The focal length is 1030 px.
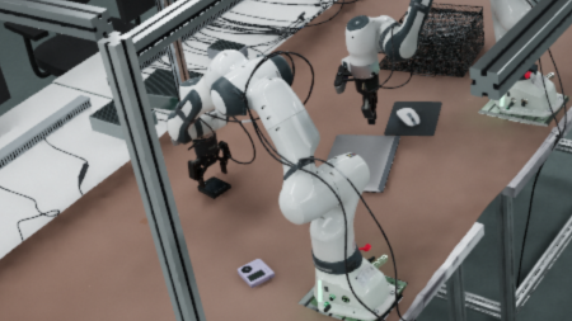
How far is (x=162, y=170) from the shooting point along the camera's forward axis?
177.6 cm

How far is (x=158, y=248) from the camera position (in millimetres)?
1865

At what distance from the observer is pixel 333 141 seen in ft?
11.012

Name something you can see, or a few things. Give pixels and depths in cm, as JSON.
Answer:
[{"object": "small black gadget", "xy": [211, 185], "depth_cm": 321.9}, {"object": "light purple gadget", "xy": [252, 277], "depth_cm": 281.6}, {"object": "black wire mesh organizer", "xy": [446, 42], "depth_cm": 352.9}]

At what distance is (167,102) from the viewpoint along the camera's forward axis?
12.116 feet

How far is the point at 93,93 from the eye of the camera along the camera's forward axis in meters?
3.917

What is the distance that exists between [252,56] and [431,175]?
1122mm

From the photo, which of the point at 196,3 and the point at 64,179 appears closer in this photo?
the point at 196,3

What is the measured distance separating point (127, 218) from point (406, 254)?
0.889 metres

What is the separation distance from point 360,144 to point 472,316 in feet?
2.705

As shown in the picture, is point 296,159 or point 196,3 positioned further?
point 296,159

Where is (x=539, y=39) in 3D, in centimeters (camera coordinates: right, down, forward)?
(33.5, -16.0, 135.0)

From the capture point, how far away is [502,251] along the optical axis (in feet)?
10.651

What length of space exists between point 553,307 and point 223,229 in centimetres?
130.9

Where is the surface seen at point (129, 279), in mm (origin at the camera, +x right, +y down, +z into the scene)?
(-443, 337, 2918)

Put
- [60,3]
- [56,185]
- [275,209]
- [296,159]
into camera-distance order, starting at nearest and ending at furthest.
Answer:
1. [60,3]
2. [296,159]
3. [275,209]
4. [56,185]

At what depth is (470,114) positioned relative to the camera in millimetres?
3365

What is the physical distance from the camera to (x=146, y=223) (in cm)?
313.0
